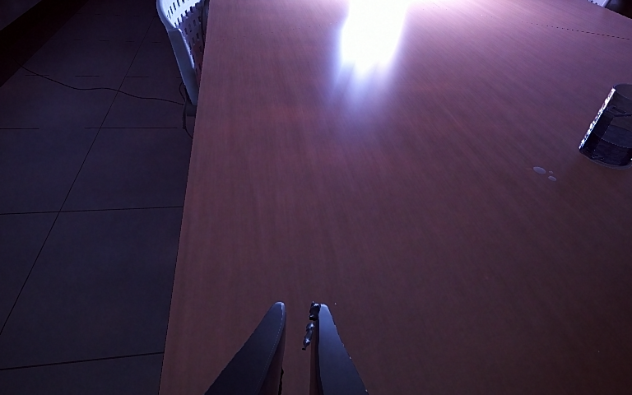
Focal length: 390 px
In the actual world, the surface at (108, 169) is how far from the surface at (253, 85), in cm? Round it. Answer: roughly 124 centimetres
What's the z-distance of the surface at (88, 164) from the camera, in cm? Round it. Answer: I'd estimate 166 centimetres.
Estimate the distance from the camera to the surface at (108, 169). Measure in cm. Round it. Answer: About 165 centimetres from the camera.
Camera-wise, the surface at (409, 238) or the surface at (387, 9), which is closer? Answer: The surface at (409, 238).
